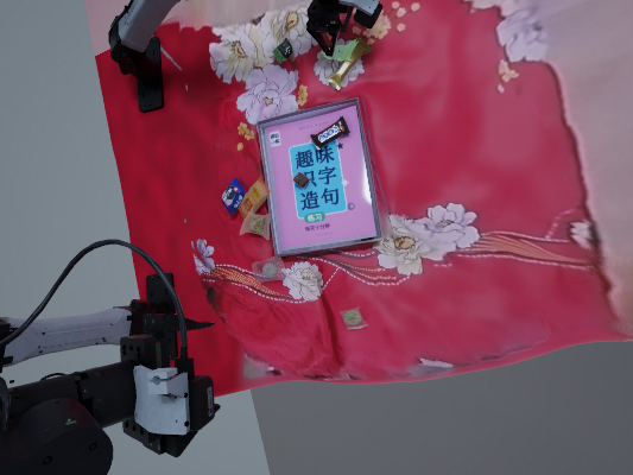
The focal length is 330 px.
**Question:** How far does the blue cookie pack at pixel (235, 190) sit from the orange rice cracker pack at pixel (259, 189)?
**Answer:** About 56 mm.

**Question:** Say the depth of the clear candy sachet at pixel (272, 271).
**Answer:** About 702 mm.

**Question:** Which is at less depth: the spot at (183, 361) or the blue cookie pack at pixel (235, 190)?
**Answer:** The spot at (183, 361).

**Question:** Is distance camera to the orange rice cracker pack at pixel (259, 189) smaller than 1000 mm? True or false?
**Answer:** True.

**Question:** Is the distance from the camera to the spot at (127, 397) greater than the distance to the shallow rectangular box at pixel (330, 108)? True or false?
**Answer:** False.

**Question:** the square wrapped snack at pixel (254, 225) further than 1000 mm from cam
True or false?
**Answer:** False.

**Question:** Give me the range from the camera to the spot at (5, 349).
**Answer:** About 419 mm.

